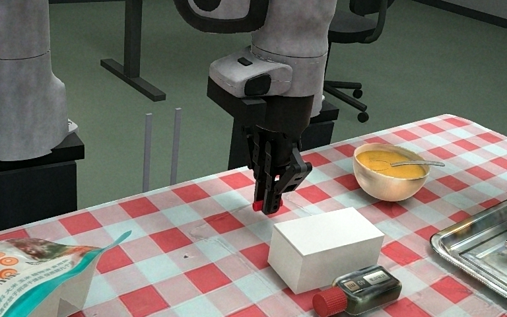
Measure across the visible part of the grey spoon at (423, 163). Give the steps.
Real span ≈ 8.0 cm
Edges: (390, 163), (443, 163)
Span in pixels = 443 - 390 = 53 px
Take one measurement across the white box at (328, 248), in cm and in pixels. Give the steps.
Real span ≈ 13.9 cm
Edges: (268, 262), (384, 237)
Span in pixels = √((384 - 268)² + (262 - 237)²) = 119 px
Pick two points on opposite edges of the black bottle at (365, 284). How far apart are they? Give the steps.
Real span ≈ 4.6 cm
Edges: (360, 269), (374, 308)
Span in pixels = √((374 - 360)² + (308 - 269)²) = 41 px
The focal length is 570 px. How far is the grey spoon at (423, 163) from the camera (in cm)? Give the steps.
Distance from the camera = focal length × real span / span in pixels = 570 × 8.0 / 53 = 86.0 cm
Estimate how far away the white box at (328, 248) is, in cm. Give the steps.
Distance from the camera = focal length × real span / span in pixels = 570 × 13.9 / 119 = 66.6 cm
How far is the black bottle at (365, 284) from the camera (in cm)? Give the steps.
Distance from the camera = focal length × real span / span in pixels = 570 × 4.6 / 41 = 64.0 cm
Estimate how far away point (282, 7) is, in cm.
59.3
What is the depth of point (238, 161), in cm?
115.5
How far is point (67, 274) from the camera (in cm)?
48.4
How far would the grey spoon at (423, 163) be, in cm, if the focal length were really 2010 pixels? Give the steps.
Distance from the camera = focal length × real span / span in pixels = 2010 × 8.0 / 53 = 303.4 cm
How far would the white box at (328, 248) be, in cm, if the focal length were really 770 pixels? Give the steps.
Distance from the camera = focal length × real span / span in pixels = 770 × 13.9 / 119 = 89.9 cm
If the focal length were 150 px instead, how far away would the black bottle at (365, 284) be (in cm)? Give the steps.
Distance from the camera = focal length × real span / span in pixels = 150 × 4.6 / 41 = 16.8 cm
